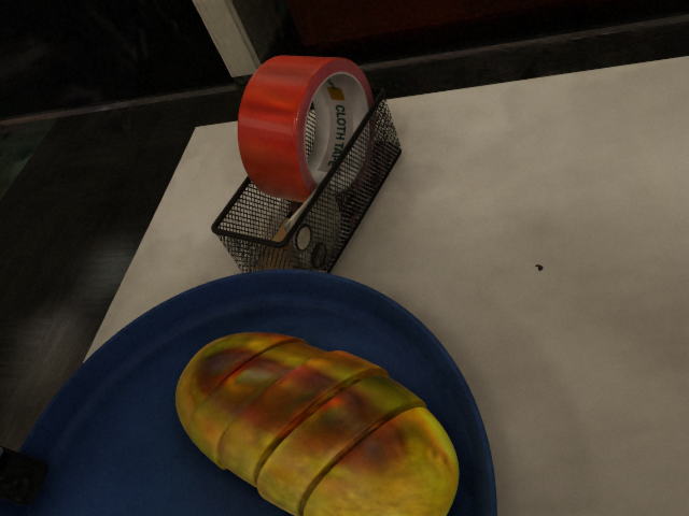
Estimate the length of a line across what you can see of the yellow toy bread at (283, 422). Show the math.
Actual size ≈ 14.5 cm
Edge pixels: (175, 391), (458, 474)
Size in pixels = √((458 - 175)² + (474 - 391)²) = 295 px
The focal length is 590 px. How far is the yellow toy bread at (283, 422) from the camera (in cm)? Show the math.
Depth = focal length × actual size / size in pixels = 590 × 14.5 / 295 = 29.0 cm
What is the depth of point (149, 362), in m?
0.34
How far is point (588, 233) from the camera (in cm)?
36.3
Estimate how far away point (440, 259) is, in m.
0.38
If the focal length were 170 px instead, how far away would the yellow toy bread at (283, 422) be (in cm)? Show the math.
Depth = focal length × actual size / size in pixels = 170 × 14.5 / 295 = 8.4 cm
